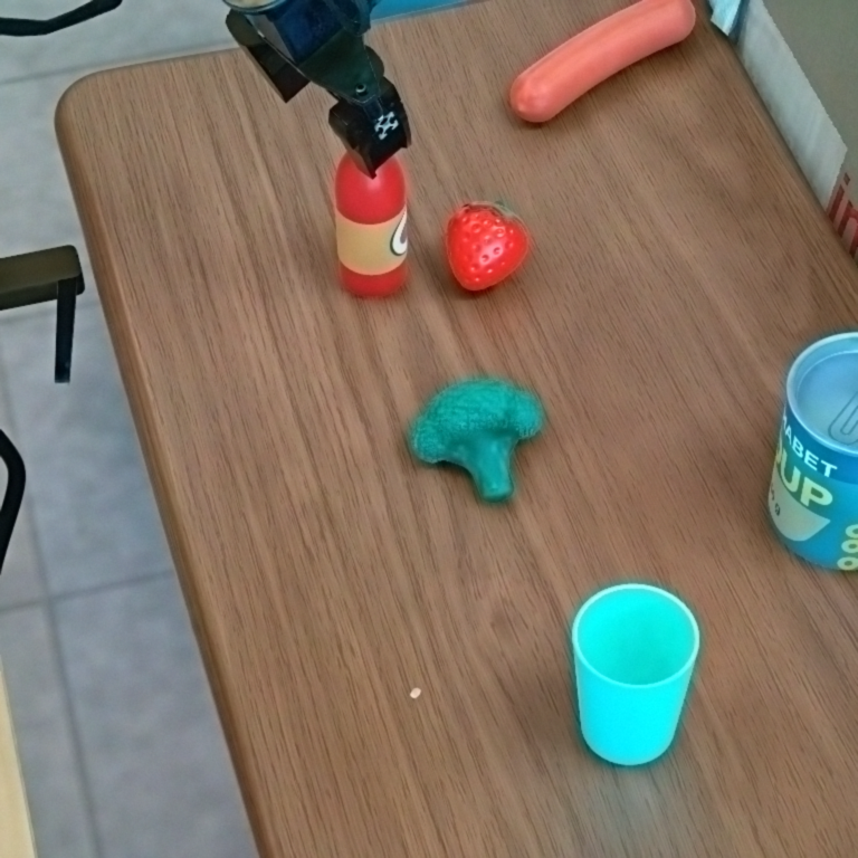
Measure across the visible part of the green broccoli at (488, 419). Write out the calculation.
Real span ≈ 4.2 cm
Endpoints: (459, 464), (511, 385)
Span in pixels = sqrt((511 - 459)^2 + (464 - 385)^2) = 95 px
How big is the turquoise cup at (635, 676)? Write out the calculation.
Real span ≈ 7.4 cm
Endpoints: (635, 584), (635, 763)
Span in pixels = 763 - 584 = 179 px
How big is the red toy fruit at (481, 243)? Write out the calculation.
Real span ≈ 3.8 cm
Endpoints: (453, 272), (512, 212)
Span in pixels = sqrt((512 - 453)^2 + (272 - 212)^2) = 84 px
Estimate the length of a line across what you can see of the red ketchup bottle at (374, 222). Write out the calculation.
Real span ≈ 3.2 cm
Endpoints: (336, 224), (406, 222)
Span in pixels = sqrt((406 - 336)^2 + (224 - 222)^2) = 70 px
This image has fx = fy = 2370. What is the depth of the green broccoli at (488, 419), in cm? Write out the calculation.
Depth = focal length * real span / span in pixels = 2370 * 4.2 / 95 = 104.8 cm
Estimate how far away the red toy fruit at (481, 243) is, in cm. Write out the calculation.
Depth = focal length * real span / span in pixels = 2370 * 3.8 / 84 = 107.2 cm
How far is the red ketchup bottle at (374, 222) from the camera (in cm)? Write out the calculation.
Depth = focal length * real span / span in pixels = 2370 * 3.2 / 70 = 108.3 cm
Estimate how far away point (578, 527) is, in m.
1.02
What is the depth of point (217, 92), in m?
1.19
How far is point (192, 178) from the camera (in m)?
1.15
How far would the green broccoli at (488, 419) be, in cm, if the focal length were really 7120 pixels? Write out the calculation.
Depth = focal length * real span / span in pixels = 7120 * 4.2 / 95 = 314.8 cm
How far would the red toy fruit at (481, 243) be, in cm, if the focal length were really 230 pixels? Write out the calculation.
Depth = focal length * real span / span in pixels = 230 * 3.8 / 84 = 10.4 cm
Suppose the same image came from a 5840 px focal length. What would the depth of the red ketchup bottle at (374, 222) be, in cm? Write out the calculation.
Depth = focal length * real span / span in pixels = 5840 * 3.2 / 70 = 267.0 cm
